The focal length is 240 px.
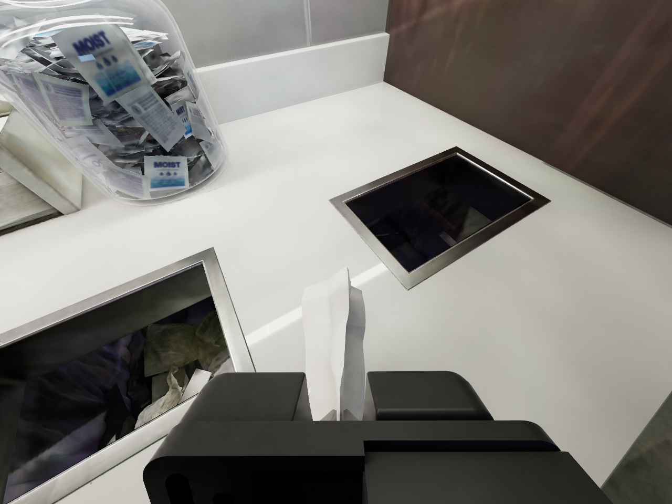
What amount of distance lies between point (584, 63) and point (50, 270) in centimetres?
77.8

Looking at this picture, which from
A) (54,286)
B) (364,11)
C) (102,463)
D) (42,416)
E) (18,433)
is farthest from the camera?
(364,11)

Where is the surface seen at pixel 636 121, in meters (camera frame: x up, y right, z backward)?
(0.174, 0.401, -0.315)

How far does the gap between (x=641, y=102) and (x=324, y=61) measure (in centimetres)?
55.1

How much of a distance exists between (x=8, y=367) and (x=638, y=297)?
0.720m

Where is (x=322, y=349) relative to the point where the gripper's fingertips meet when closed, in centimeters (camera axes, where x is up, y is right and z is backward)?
(3.0, -1.1, -2.3)

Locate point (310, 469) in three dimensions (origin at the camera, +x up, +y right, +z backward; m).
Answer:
(-0.030, -0.004, -0.033)

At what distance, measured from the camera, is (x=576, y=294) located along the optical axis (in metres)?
0.270

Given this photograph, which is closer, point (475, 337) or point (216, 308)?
point (475, 337)

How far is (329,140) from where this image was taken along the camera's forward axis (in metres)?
0.484

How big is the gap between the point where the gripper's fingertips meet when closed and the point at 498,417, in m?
0.160

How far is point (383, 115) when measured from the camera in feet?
1.789

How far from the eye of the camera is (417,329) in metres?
0.250

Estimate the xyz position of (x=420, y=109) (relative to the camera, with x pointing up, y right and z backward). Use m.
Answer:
(0.336, 0.199, -0.557)

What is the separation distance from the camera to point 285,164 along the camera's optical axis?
0.437 m

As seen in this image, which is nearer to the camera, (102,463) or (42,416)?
(102,463)

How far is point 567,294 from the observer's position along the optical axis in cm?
27.0

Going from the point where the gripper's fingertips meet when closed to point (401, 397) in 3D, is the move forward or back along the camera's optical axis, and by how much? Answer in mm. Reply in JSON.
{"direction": "back", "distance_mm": 97}

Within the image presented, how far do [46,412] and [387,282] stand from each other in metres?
0.551

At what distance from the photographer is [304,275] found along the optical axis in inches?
11.54

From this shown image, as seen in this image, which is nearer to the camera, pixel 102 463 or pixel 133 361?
pixel 102 463

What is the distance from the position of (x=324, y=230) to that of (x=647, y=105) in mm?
446

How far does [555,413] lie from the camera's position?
0.205 metres

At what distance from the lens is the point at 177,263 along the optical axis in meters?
0.306

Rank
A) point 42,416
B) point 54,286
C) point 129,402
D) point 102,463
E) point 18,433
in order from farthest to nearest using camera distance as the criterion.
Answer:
point 129,402
point 42,416
point 18,433
point 54,286
point 102,463

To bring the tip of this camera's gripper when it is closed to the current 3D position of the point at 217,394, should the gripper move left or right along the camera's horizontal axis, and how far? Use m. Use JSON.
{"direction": "left", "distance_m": 0.024}

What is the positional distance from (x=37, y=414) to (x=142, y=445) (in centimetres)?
33.2
